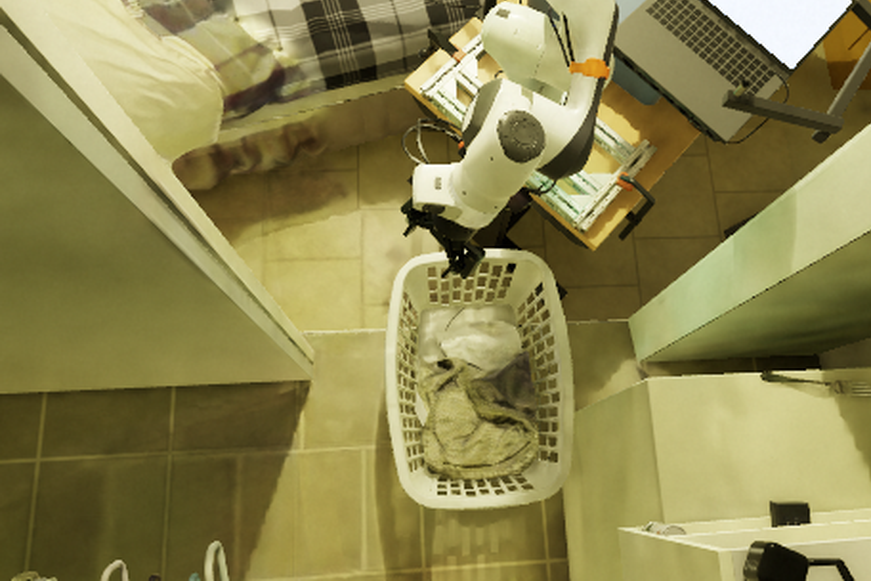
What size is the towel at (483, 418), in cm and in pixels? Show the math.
Real span ≈ 27.6 cm
Edges: (418, 418), (529, 418)
Span in the image = 529 - 418 = 111 px
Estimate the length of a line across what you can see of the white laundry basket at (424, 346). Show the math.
Real span ≈ 43.4 cm
Edges: (384, 379), (572, 379)
Span in the image = 572 - 384 = 188 px
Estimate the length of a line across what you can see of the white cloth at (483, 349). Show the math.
Real span ≈ 14.8 cm
Edges: (470, 323), (495, 372)
Span in the image = √((495 - 470)² + (372 - 323)²) = 55 px
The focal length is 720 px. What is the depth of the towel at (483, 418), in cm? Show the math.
Distance = focal length · real span / span in the image = 720 · 27.6 / 111 = 179.0 cm
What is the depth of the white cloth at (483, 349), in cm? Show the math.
Distance = focal length · real span / span in the image = 720 · 14.8 / 55 = 193.7 cm
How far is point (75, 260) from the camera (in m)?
0.856
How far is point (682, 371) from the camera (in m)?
1.972
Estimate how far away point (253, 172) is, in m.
2.433
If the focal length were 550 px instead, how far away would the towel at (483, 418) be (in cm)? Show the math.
Distance = focal length · real span / span in the image = 550 · 27.6 / 111 = 136.8 cm
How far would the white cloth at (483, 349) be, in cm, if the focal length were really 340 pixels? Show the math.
Distance = focal length · real span / span in the image = 340 · 14.8 / 55 = 91.5 cm
